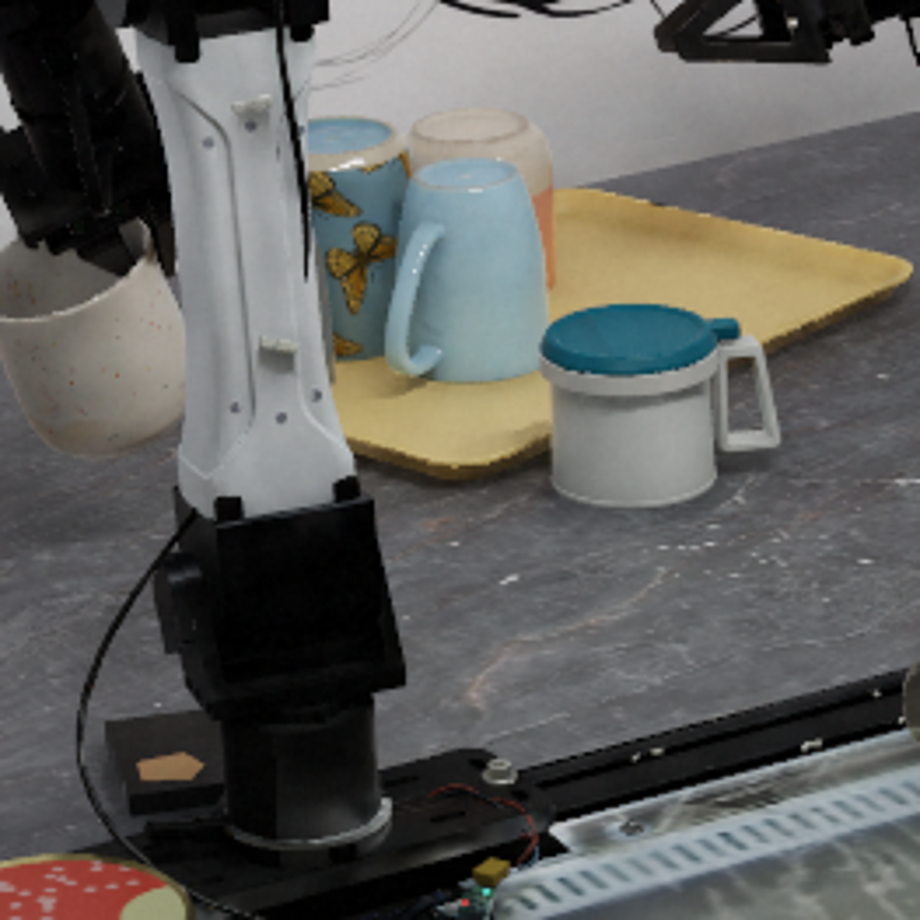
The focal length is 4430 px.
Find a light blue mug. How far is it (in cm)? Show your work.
Position in the image: (484, 211)
Edge pixels: (466, 157), (466, 384)
Span in pixels = 384 - 157 = 227 px
Physical span ≈ 12.4 cm
Depth = focal length × physical span / span in pixels = 4430 × 12.4 / 227 = 242.0 cm
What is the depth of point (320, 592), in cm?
176.6
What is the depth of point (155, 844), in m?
1.807
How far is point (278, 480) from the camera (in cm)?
175.6
